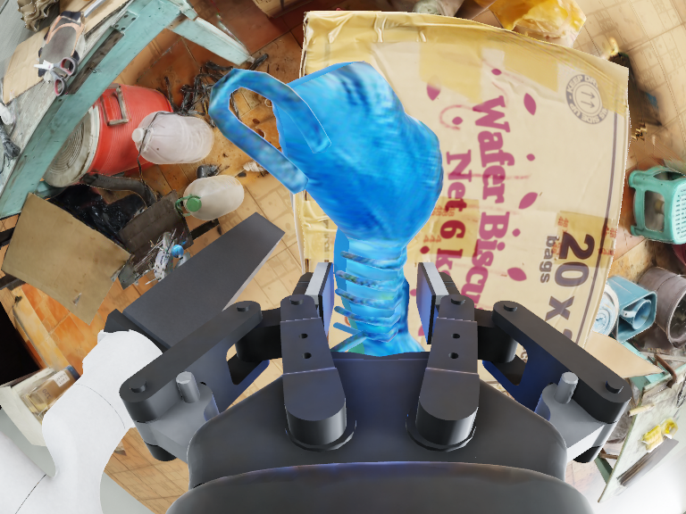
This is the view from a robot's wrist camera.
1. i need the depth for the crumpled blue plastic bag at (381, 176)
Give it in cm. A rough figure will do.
13 centimetres
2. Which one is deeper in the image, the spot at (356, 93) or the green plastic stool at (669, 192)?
the green plastic stool at (669, 192)
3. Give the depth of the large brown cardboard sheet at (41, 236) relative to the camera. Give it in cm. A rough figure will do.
82 centimetres
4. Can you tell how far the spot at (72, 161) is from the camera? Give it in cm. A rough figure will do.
76 centimetres
